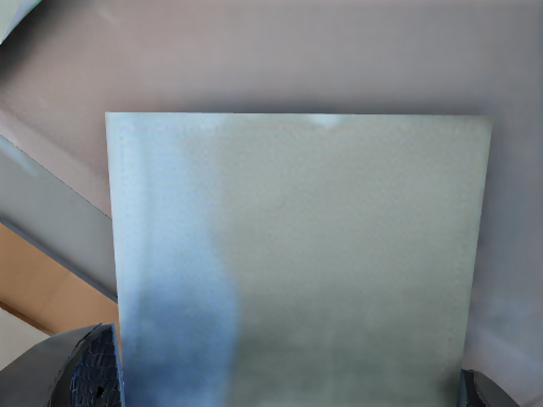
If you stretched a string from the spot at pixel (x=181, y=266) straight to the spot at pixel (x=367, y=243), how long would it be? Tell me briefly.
I get 4.8 centimetres.

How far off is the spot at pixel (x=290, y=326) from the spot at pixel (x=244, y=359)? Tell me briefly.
approx 1.6 centimetres

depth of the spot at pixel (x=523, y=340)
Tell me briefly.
Approximately 11.7 centimetres.

